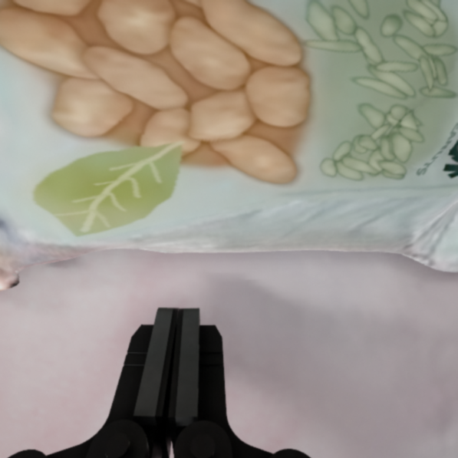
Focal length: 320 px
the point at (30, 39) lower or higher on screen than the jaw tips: higher
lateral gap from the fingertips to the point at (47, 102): 3 cm to the left
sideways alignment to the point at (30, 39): 3 cm to the left
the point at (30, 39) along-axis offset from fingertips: 2 cm
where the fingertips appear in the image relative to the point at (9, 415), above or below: above
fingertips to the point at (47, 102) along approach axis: 2 cm
